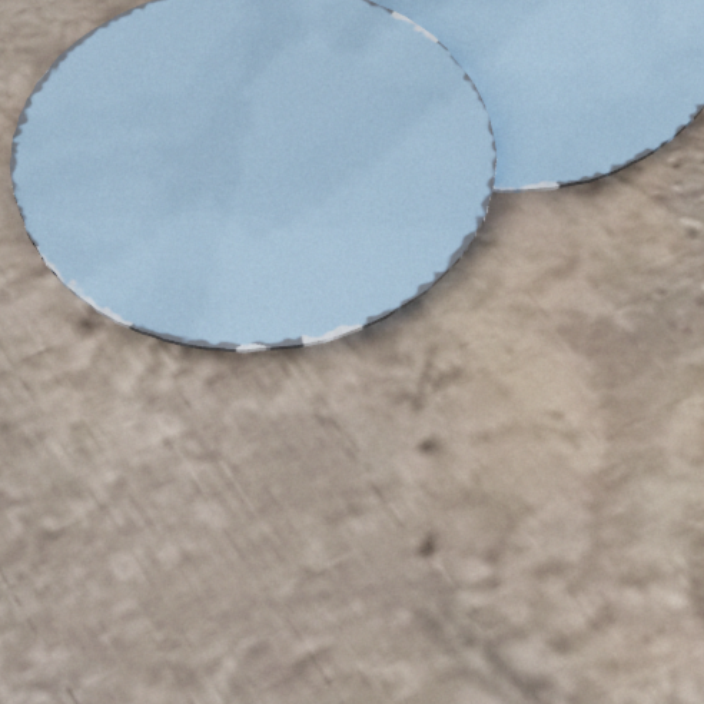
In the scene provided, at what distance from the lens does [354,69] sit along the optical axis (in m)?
0.671

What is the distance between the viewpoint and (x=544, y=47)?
26.75 inches

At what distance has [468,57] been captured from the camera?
67.7 cm

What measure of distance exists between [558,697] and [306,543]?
0.066m

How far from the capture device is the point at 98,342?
0.623 metres

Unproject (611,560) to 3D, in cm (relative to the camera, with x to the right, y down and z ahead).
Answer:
(5.6, 4.5, 58.7)

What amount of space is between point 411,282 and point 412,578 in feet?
0.263

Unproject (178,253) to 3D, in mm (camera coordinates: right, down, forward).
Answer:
(-41, -23, 636)

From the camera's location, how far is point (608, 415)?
61.1 centimetres

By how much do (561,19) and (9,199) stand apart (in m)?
0.149

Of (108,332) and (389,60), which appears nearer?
(108,332)

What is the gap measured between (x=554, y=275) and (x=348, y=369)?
56 mm

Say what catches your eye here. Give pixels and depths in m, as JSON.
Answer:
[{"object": "blue disc", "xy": [235, 183], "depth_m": 0.649}]

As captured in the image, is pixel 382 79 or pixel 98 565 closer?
pixel 98 565

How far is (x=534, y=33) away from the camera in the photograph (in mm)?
683

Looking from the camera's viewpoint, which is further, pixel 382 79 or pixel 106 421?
pixel 382 79

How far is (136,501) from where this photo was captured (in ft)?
1.954

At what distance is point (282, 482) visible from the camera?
59.9 cm
